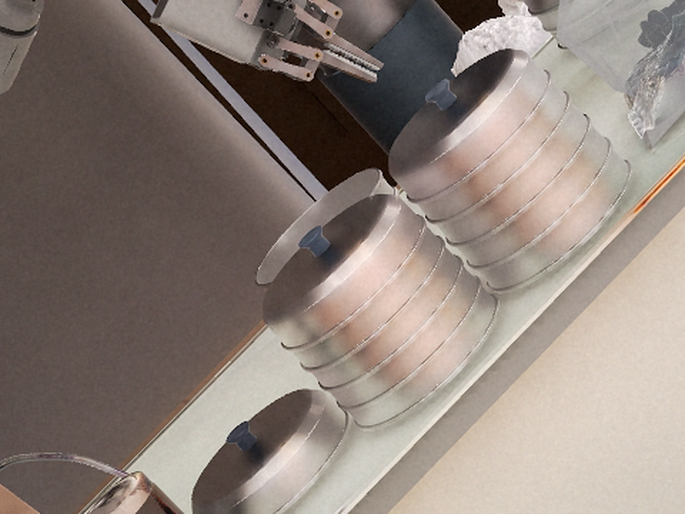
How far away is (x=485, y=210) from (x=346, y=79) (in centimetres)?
96.2

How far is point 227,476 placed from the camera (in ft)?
8.74

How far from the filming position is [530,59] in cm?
261.7

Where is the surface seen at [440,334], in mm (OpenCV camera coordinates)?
(78, 62, 2568)

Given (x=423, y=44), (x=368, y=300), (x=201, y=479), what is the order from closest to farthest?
(x=368, y=300) → (x=201, y=479) → (x=423, y=44)

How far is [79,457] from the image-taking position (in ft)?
9.12

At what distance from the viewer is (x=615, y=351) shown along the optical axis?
2605 millimetres

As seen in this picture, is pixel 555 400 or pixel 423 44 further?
pixel 423 44

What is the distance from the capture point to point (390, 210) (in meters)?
2.58

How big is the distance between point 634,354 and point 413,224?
0.21 meters

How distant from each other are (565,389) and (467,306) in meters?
0.10

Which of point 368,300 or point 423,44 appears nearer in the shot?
point 368,300

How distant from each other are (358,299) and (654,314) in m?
0.25

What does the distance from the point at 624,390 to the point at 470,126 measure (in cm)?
25.1

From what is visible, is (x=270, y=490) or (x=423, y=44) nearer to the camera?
(x=270, y=490)

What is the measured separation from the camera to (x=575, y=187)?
8.505ft

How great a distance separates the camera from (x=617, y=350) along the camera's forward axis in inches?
102.56

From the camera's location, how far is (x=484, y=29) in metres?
3.29

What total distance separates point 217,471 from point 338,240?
0.24 metres

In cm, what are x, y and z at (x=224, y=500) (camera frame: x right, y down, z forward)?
(-9.6, 19.9, 262.8)

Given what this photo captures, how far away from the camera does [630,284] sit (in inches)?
102.53

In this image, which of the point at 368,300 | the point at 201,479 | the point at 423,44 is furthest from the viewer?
the point at 423,44

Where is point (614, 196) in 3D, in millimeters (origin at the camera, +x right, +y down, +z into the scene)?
(221, -49, 2610)
